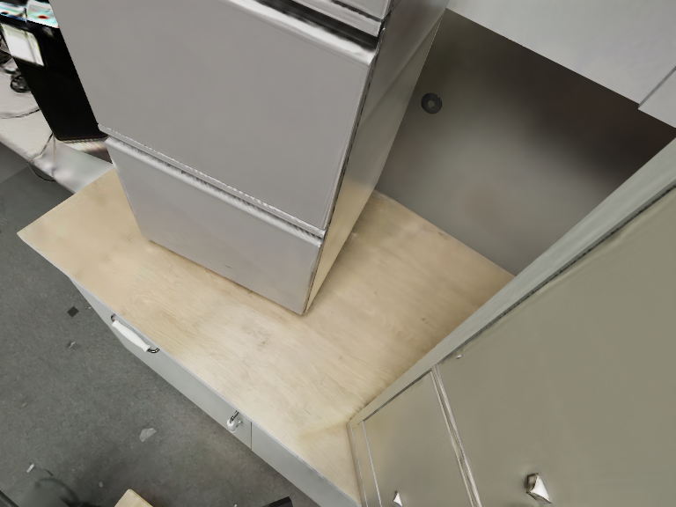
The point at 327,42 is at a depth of 36 centimeters.
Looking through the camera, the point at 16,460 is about 138 centimeters away.
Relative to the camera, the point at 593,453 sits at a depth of 23 centimeters.
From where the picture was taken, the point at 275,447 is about 101 centimeters away.
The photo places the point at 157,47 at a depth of 45 centimeters.
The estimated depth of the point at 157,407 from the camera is 154 centimeters.
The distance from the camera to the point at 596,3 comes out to 63 centimeters.
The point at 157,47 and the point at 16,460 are 158 centimeters apart.
